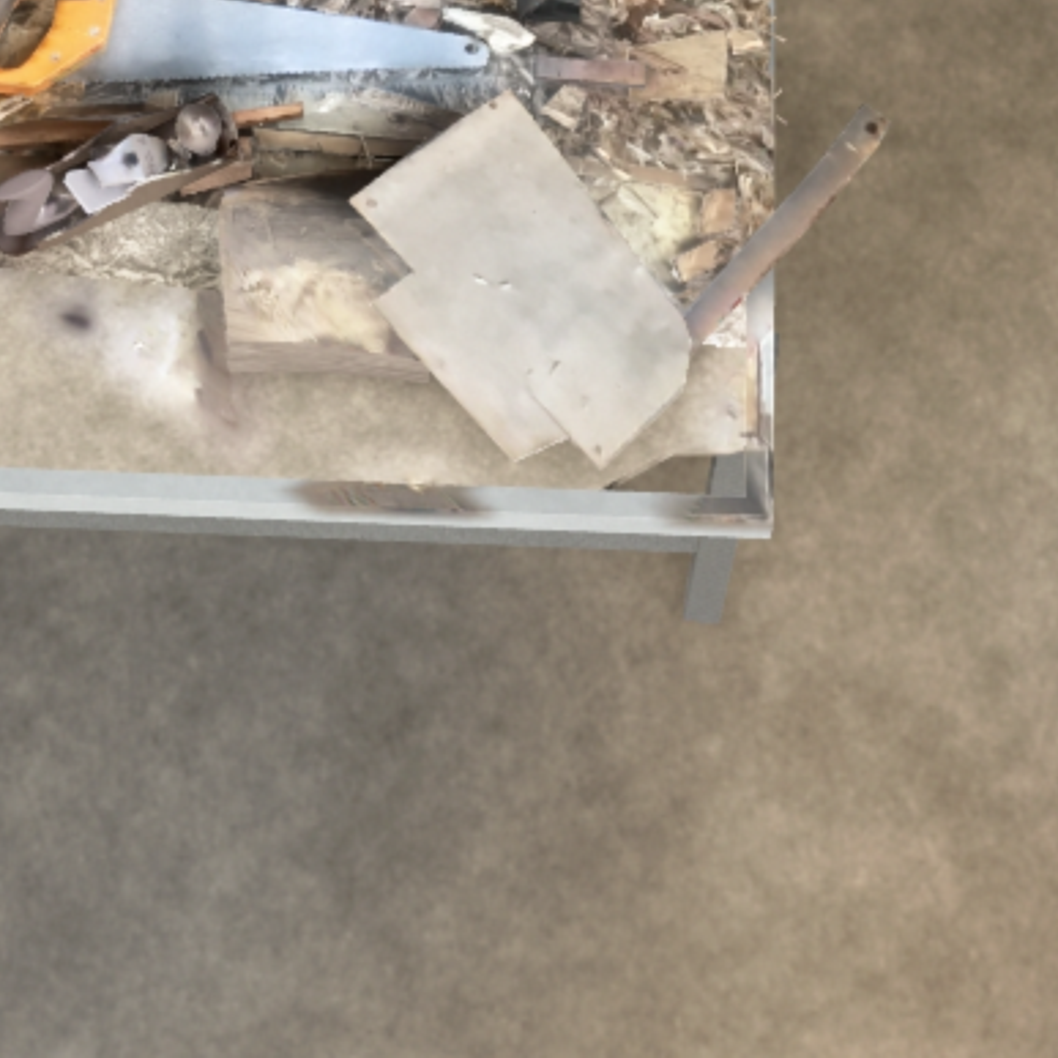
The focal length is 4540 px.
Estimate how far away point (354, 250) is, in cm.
408.4
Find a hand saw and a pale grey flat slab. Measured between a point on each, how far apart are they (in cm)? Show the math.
Hand saw: pixel (105, 45), depth ≈ 425.0 cm
Pale grey flat slab: pixel (490, 217), depth ≈ 409.9 cm
Difference in the image plane ≈ 37.7 cm
Depth difference = 425.0 - 409.9 = 15.1 cm
Total distance = √(difference in the image plane² + depth difference²) = √(37.7² + 15.1²) = 40.6 cm
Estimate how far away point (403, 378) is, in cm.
409.7
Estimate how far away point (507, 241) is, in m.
4.089
